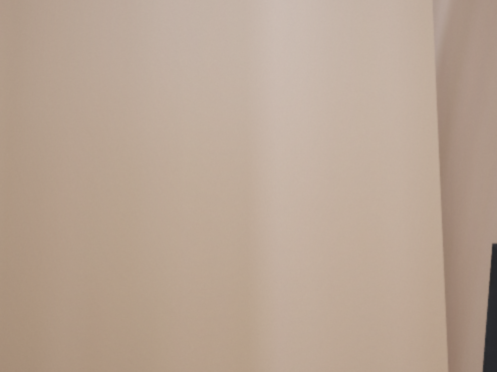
[request] how much to nudge the hand left or right for the surface at 64,73
[meters] Answer in JSON. Positive means right.
[reply] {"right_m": -0.051}
[request] how much to nudge the hand left or right for the surface at 399,288
[meters] Answer in JSON. Use signs: + is right.
[reply] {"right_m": 0.039}
[request] For the surface at 64,73, give the up-or-down offset from the gripper's boresight in the wrist image. [meters] Answer in JSON. Positive means down.
[reply] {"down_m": -0.025}
[request] Project the fingertip-to-surface at 64,73 vector onto the approach axis: how long is it? [meters] Answer in JSON.
[reply] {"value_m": 0.094}
[request] Distance of the surface at 399,288 from the lens? [meters] Answer in JSON.
[reply] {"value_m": 0.162}
